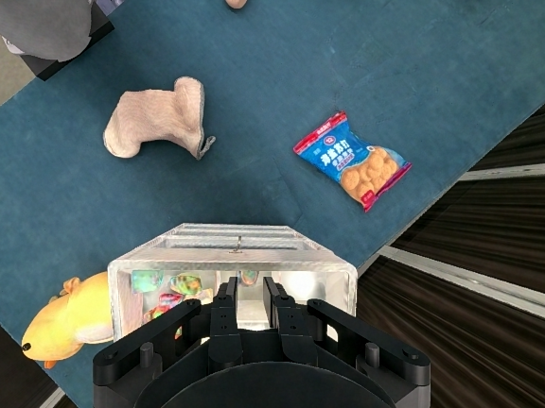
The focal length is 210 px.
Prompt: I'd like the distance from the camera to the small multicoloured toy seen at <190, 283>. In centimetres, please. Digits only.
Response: 19

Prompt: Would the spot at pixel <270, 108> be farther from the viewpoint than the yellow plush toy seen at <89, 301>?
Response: yes

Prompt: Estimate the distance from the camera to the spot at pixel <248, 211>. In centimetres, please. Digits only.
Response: 42

